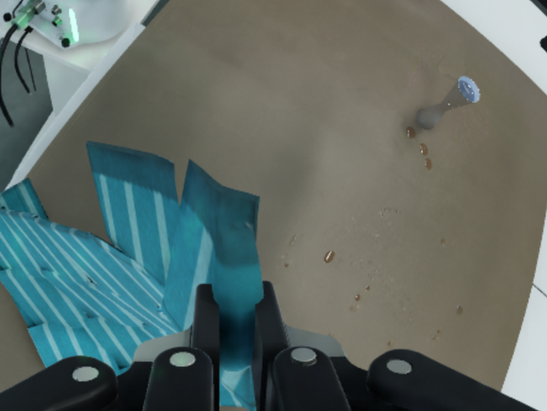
i need the depth for the hourglass-shaped container @ 429,115
(a) 141.0 centimeters
(b) 270.0 centimeters
(c) 73.7 centimeters
(d) 516.8 centimeters
c
i need the depth for the spot at pixel 525,280
(a) 76.3 centimeters
(b) 204.3 centimeters
(c) 124.9 centimeters
a
i need the depth for the spot at pixel 65,373
(a) 7.6 centimeters
(b) 5.0 centimeters
a
i need the depth for the spot at pixel 292,141
(a) 32.0 centimeters
(b) 65.9 centimeters
b
i need the depth for the spot at pixel 285,29
(a) 16.1 centimeters
(b) 26.4 centimeters
(c) 71.4 centimeters
(d) 43.4 centimeters
c
i need the depth for the spot at pixel 44,194
(a) 105.8 centimeters
(b) 215.4 centimeters
(c) 25.5 centimeters
(d) 51.9 centimeters
d
